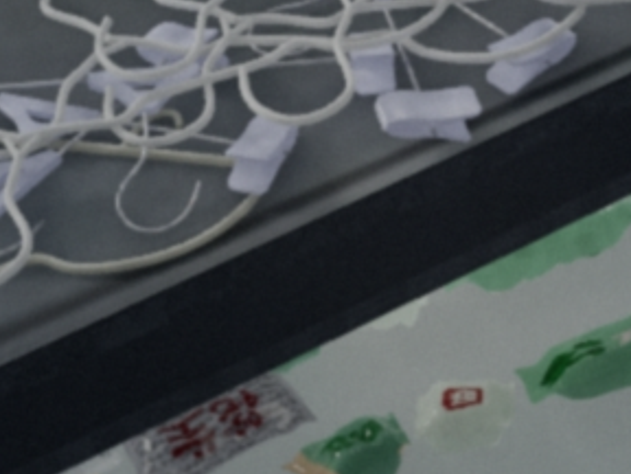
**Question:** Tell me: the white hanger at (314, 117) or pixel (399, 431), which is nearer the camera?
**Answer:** the white hanger at (314, 117)

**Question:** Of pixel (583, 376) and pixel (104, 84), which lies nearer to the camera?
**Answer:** pixel (104, 84)

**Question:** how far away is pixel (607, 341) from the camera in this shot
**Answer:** 1299 mm

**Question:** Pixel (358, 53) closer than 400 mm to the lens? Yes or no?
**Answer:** no

